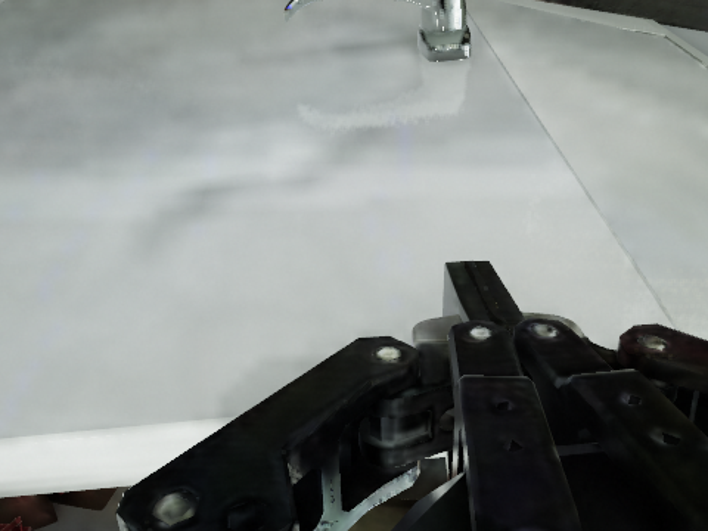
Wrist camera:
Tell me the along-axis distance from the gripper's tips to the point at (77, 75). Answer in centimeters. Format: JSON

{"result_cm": 30.0}

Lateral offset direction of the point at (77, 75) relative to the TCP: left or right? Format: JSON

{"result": "left"}

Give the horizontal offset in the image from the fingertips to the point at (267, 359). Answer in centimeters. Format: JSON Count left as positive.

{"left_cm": 5.3}

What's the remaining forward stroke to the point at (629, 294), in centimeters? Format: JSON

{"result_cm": 2.3}

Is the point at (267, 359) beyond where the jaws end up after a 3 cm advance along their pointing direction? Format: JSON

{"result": false}

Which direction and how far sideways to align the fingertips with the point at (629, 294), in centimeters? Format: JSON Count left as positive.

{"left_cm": -5.6}

